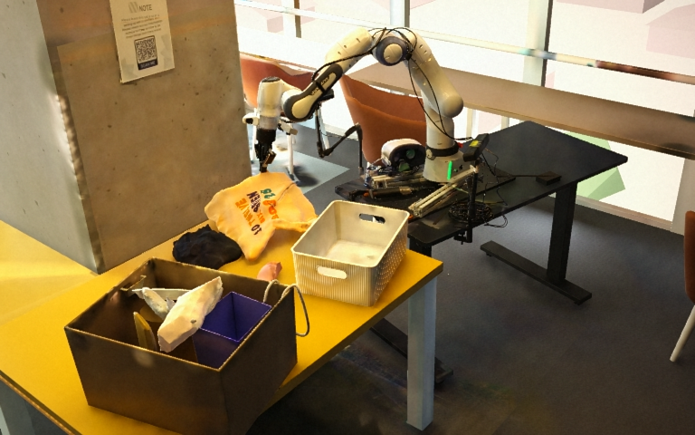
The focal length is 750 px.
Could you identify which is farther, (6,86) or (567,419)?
(567,419)

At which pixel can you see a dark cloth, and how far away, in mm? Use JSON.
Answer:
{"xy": [195, 246], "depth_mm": 2538}

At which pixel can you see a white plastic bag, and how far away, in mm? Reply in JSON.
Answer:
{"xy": [191, 317], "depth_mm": 1848}

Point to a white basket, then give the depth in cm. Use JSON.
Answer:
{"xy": [339, 234], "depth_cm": 275.0}

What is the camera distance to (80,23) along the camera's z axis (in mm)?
2287

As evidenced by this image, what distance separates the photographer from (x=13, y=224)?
9.679 feet

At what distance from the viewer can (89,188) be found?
2.481 m

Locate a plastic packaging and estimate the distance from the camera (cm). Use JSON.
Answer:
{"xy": [156, 301], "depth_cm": 194.3}

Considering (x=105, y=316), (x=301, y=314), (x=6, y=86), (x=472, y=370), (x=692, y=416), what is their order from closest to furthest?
1. (x=105, y=316)
2. (x=301, y=314)
3. (x=6, y=86)
4. (x=692, y=416)
5. (x=472, y=370)

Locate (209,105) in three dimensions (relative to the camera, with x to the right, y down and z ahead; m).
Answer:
(-0.514, -0.417, 2.787)

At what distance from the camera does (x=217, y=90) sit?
279.7 cm

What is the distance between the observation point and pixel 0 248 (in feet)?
9.172

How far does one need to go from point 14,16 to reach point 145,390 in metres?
1.244

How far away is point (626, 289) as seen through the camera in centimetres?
370.9

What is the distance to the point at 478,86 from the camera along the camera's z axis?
4233 millimetres

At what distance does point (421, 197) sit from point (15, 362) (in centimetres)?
160.1

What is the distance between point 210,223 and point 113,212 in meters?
0.432

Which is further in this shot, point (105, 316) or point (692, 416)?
point (692, 416)

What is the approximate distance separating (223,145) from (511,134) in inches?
57.25

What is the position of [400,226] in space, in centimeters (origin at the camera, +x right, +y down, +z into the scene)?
(17.8, 2.9, 252.1)

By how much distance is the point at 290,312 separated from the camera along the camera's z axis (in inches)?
80.28
